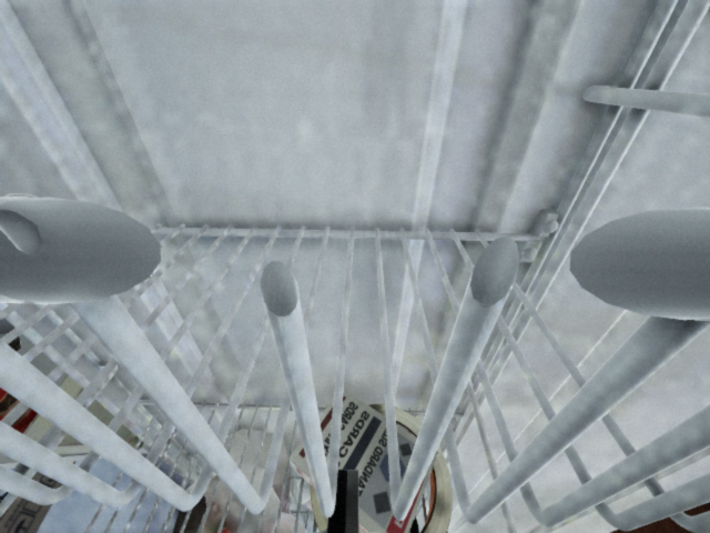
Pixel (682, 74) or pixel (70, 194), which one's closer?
Pixel (682, 74)
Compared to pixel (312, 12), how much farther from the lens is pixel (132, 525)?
Approximately 0.907 m
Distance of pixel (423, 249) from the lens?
Approximately 0.161 m
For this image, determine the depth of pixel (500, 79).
Approximately 0.111 m
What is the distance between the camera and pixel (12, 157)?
Approximately 0.127 m
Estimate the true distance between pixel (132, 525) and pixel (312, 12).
Approximately 1.625 m
